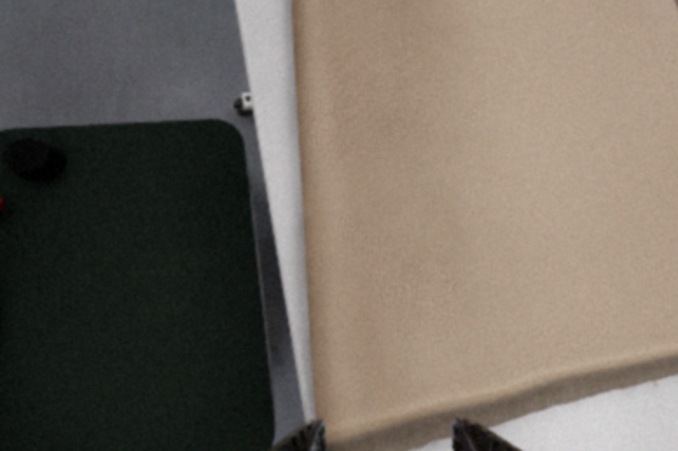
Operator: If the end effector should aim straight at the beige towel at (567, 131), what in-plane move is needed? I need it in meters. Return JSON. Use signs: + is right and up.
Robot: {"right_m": 0.13, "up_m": 0.08}
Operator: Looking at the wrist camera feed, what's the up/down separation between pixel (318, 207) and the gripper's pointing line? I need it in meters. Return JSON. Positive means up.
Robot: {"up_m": 0.05}
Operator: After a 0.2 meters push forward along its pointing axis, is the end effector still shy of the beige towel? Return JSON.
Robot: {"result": false}
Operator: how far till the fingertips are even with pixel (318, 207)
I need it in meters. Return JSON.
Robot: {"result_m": 0.07}
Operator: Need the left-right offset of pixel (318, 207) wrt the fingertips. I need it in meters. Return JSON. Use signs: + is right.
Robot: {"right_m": -0.03}
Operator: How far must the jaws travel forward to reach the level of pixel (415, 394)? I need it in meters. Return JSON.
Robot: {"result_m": 0.04}
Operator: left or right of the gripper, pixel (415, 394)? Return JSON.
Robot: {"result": "right"}
